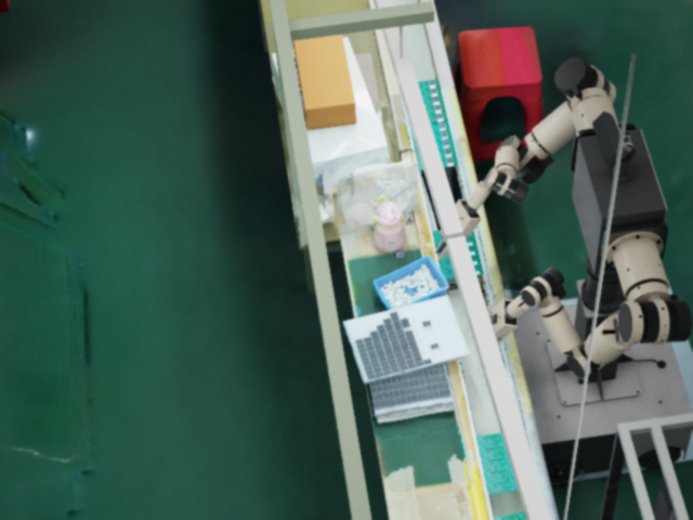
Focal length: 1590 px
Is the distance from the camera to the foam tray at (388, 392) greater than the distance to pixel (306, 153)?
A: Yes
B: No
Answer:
A
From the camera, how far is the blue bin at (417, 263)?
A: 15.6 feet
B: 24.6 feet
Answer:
A
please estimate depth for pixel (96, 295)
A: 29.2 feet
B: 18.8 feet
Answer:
B
